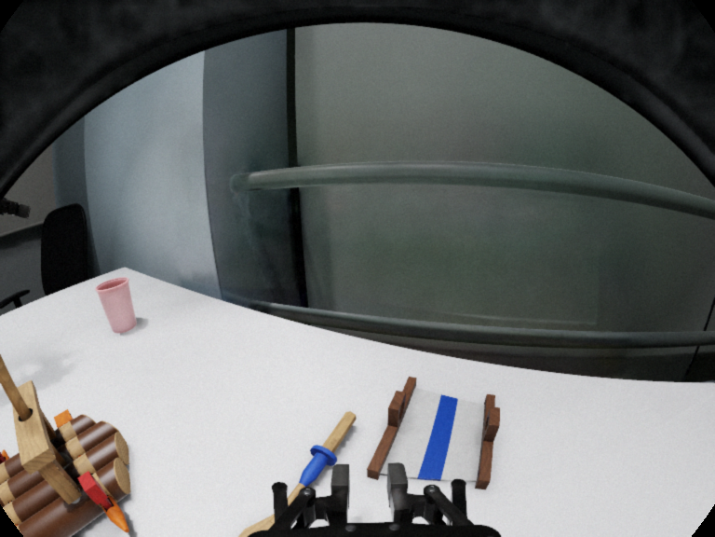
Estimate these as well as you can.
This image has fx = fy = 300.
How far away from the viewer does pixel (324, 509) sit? roughly 3.9 in
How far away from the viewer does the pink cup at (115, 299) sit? roughly 14.8 in
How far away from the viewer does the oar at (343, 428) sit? roughly 8.8 in
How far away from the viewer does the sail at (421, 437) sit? roughly 8.8 in
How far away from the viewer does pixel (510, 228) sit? roughly 32.3 in
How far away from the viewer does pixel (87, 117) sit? roughly 31.3 in
